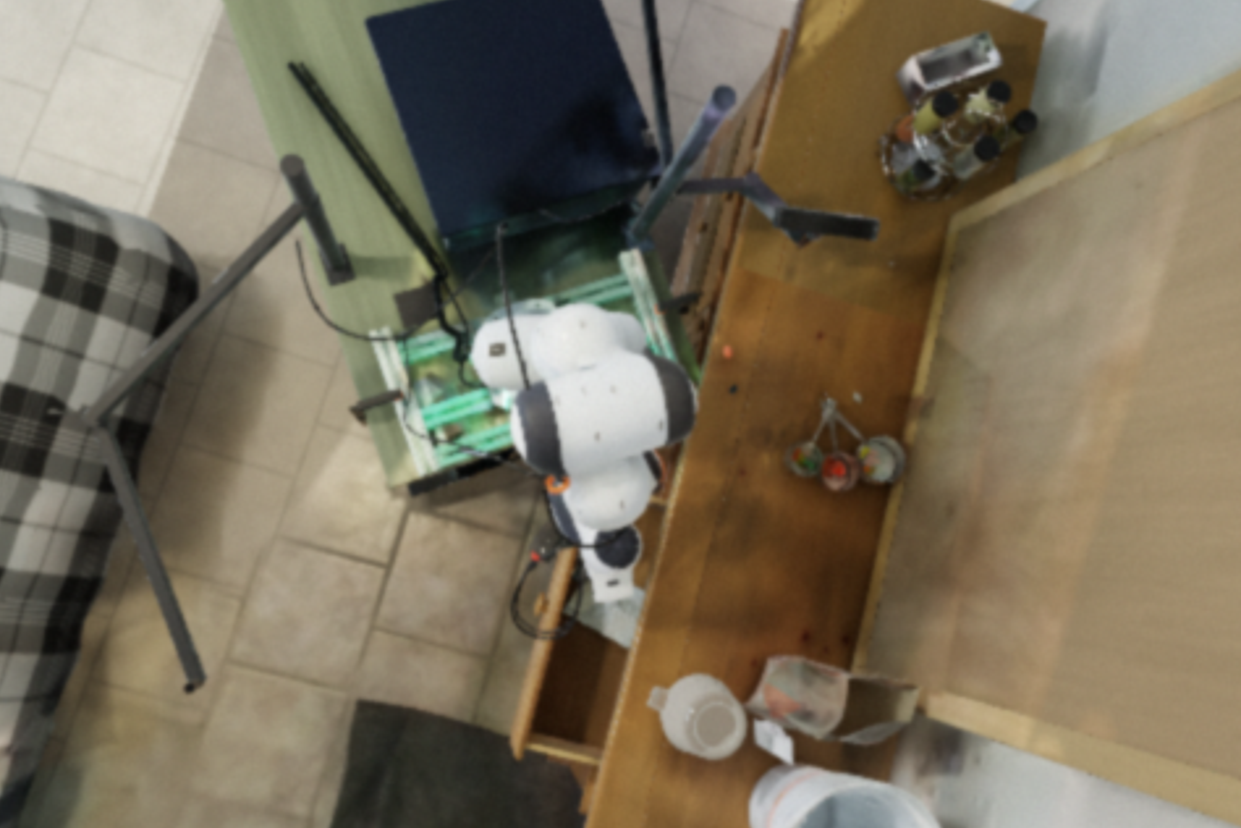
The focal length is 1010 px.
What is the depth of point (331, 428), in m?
2.527
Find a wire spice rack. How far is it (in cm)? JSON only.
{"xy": [909, 155], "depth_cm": 188.5}
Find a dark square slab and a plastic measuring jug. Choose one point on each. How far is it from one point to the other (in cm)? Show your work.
Dark square slab: pixel (485, 134), depth ≈ 170.4 cm
Plastic measuring jug: pixel (710, 719), depth ≈ 160.7 cm
Difference across the image ≈ 102.6 cm
Depth difference = 170.4 - 160.7 = 9.7 cm
Distance = √(difference across the image² + depth difference²) = √(102.6² + 9.7²) = 103.1 cm
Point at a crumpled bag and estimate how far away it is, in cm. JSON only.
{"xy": [873, 703], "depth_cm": 163.3}
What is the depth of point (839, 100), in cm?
192.1
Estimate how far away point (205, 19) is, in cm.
260.1
